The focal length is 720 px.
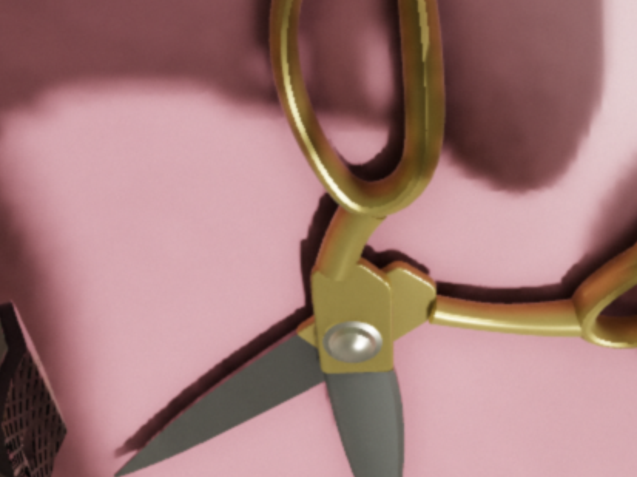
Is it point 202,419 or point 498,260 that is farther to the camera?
point 202,419

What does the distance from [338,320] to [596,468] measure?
0.367 ft

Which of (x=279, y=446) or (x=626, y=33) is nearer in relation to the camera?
(x=626, y=33)

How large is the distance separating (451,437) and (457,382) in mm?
26

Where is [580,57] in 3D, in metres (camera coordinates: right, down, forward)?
(0.053, -0.037, 0.142)

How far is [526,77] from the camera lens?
145 mm

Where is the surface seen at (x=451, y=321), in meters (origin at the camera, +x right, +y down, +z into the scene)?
(0.033, 0.021, 0.176)

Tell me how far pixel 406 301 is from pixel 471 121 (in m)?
0.049

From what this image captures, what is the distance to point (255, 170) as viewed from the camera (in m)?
0.164

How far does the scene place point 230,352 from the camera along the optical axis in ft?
0.660

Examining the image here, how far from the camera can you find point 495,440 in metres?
0.219

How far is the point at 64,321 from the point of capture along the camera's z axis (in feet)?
0.648

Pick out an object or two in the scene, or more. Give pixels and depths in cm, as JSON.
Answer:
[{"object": "gold handled scissors", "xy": [343, 352], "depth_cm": 17.9}]

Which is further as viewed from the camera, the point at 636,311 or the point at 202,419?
the point at 202,419

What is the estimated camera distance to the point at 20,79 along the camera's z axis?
15.5 centimetres

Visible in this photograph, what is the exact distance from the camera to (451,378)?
203 millimetres

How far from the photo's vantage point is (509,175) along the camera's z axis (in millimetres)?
160

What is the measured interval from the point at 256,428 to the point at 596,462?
10.9 cm
